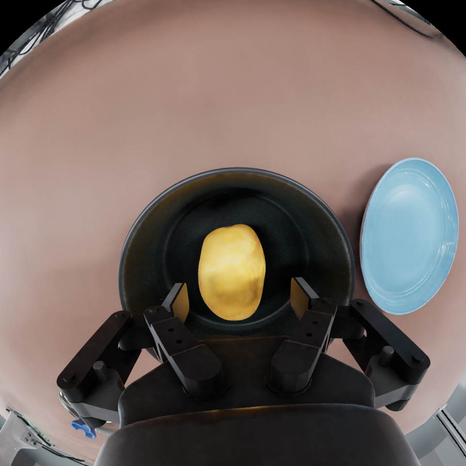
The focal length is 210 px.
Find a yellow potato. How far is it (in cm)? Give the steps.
Location: (229, 255)
Opposite edges: (232, 225), (232, 320)
Size in the image = 320 - 225 = 95 px
Physical size ≈ 8.5 cm
Depth = focal length × physical size / size in the image = 210 × 8.5 / 95 = 18.8 cm
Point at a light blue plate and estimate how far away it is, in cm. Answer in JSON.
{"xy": [407, 196], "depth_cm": 19.5}
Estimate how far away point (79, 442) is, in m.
0.39
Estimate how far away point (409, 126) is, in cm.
17.3
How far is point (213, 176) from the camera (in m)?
0.12
